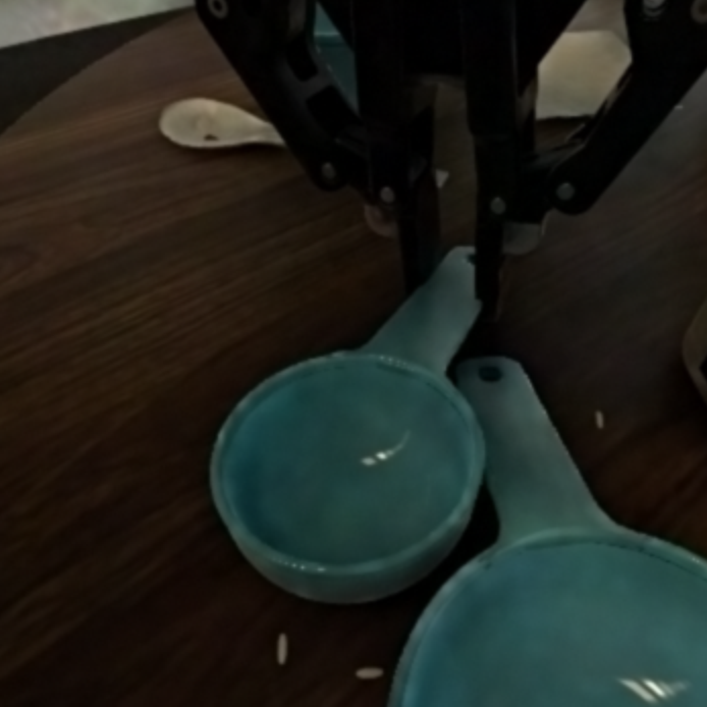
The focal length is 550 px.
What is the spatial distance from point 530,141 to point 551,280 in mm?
64

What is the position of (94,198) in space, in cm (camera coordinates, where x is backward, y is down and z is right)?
(-26.6, -6.8, -11.0)

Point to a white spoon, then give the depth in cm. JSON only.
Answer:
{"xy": [192, 119], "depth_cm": 29.8}

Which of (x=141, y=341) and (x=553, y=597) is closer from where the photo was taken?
(x=553, y=597)

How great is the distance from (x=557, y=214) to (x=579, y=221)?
0.40 inches

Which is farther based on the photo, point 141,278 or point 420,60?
point 141,278

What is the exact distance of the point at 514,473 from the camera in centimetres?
12.6

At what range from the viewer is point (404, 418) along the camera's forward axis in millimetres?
155

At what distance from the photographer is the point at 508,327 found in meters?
0.190

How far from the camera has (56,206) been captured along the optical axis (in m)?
0.264

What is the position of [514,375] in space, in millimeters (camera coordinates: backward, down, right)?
(-163, 7, 51)

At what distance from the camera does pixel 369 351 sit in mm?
149

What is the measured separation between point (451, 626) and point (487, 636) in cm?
1.4

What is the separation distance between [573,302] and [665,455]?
6.7cm

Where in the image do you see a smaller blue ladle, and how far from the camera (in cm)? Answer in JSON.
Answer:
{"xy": [345, 430], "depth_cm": 16.0}

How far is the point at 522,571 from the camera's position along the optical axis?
0.377ft

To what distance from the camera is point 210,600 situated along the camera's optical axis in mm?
144

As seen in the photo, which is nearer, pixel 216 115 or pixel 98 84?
pixel 216 115

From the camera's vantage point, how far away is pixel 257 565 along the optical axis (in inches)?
4.58
